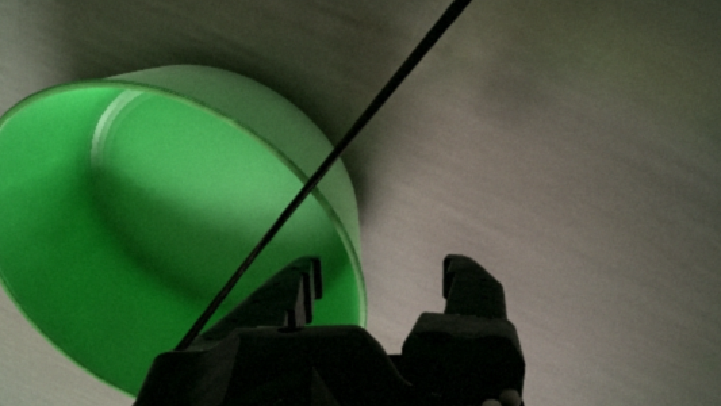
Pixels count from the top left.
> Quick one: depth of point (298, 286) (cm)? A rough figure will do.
Maybe 19 cm.
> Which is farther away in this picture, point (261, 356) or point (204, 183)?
That's point (204, 183).
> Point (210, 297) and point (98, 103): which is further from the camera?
Looks like point (210, 297).
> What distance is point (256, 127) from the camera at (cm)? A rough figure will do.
The depth is 19 cm.
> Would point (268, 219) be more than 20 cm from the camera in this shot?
Yes.
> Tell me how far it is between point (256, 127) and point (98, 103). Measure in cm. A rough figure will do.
~7 cm
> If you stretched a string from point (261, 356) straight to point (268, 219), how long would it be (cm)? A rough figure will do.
I'd say 12 cm.
